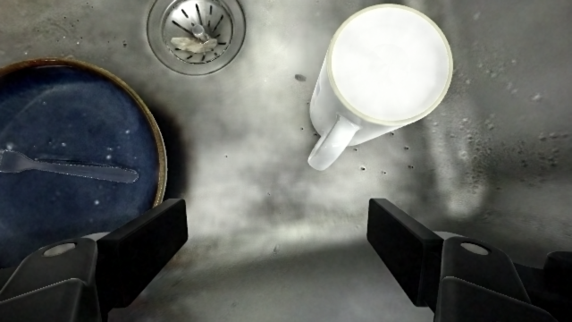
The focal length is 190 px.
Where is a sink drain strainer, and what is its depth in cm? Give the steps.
Pixel: (178, 22)
Endpoints: (164, 32), (232, 32)
Span in pixels = 232 - 164 = 68 px
Actual span ≈ 8.2 cm
Depth = focal length * actual span / span in pixels = 190 * 8.2 / 68 = 22.9 cm
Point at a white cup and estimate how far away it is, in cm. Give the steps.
Pixel: (382, 49)
Endpoints: (338, 27), (392, 130)
Span in pixels = sqrt((392 - 338)^2 + (130 - 27)^2) = 116 px
Actual span ≈ 7.5 cm
Depth = focal length * actual span / span in pixels = 190 * 7.5 / 116 = 12.3 cm
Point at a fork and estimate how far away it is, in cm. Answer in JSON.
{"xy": [113, 173], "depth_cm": 19.0}
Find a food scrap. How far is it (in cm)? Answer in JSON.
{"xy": [213, 42], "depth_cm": 24.6}
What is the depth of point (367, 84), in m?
0.12
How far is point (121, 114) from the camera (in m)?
0.20
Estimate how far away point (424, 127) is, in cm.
21.7
